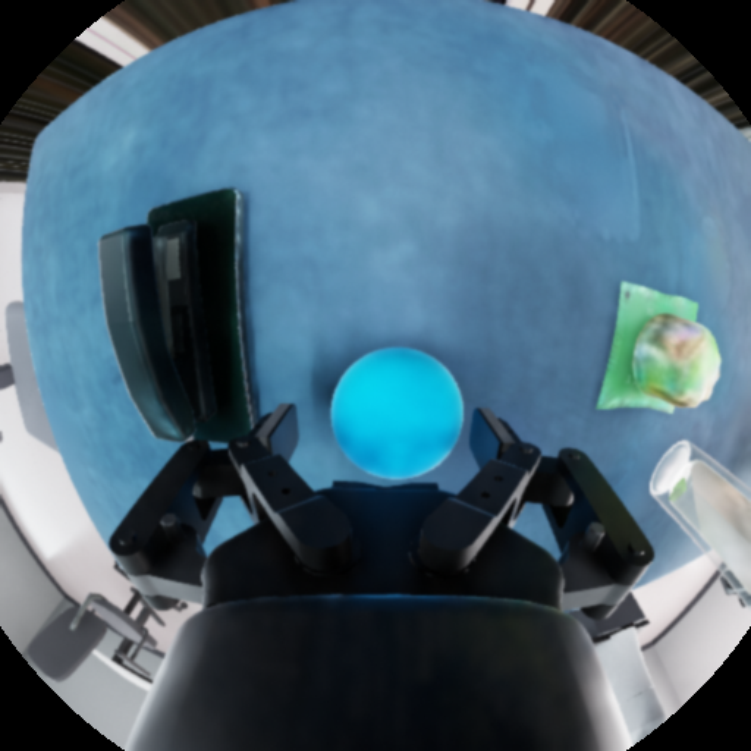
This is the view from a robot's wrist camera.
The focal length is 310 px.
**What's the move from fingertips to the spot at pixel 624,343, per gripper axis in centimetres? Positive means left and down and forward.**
[-16.0, -3.9, 2.3]

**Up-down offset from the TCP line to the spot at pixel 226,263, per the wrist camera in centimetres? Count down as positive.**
-8.1

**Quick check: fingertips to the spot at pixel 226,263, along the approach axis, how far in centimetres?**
2.2

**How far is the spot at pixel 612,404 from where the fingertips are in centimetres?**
16.2

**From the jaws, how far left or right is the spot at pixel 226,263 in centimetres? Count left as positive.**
8.8

